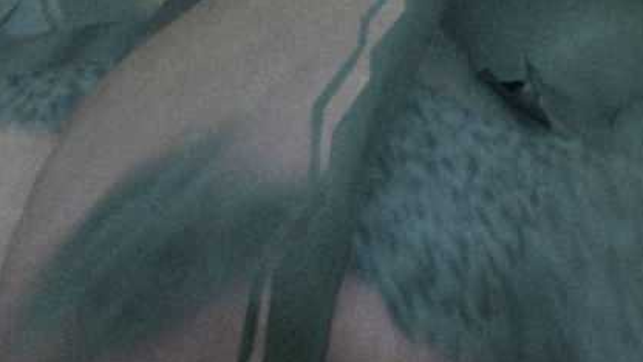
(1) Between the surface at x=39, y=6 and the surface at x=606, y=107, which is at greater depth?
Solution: the surface at x=39, y=6
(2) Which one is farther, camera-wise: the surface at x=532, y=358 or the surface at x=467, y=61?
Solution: the surface at x=467, y=61
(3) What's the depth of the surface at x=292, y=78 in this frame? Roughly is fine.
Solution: about 3 in
